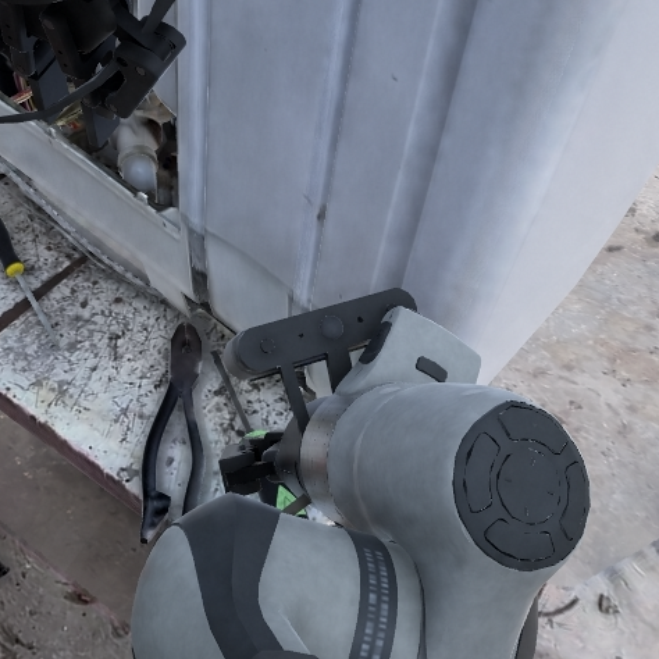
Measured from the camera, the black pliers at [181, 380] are 0.863 m away.
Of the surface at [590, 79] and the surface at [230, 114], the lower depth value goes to the surface at [590, 79].
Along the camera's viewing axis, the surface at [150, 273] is 0.895 m out.
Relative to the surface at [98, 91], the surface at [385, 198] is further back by 0.117 m.
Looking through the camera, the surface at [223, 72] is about 0.626 m away.
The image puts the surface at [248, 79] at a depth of 0.614 m.
